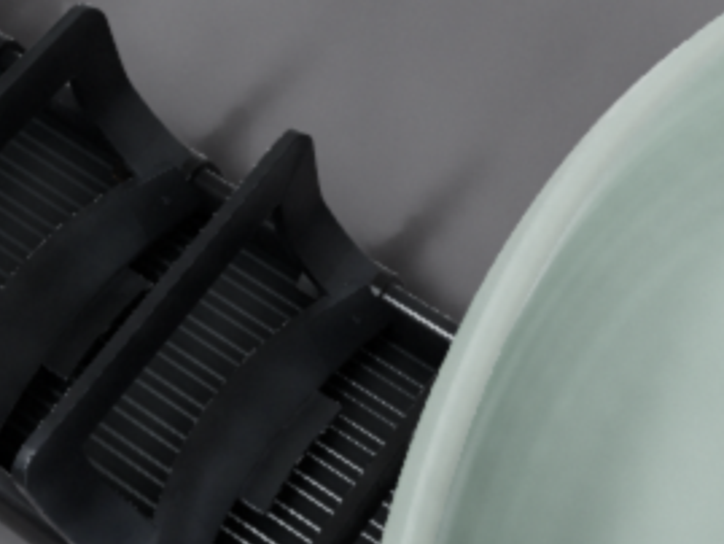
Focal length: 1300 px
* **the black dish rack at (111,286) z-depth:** 0.362 m.
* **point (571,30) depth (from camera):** 0.418 m.
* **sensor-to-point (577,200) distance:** 0.125 m.
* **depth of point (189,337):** 0.364 m.
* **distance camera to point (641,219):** 0.157 m.
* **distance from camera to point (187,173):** 0.368 m.
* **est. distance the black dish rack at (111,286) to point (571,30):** 0.168 m.
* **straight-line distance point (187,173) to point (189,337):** 0.046 m.
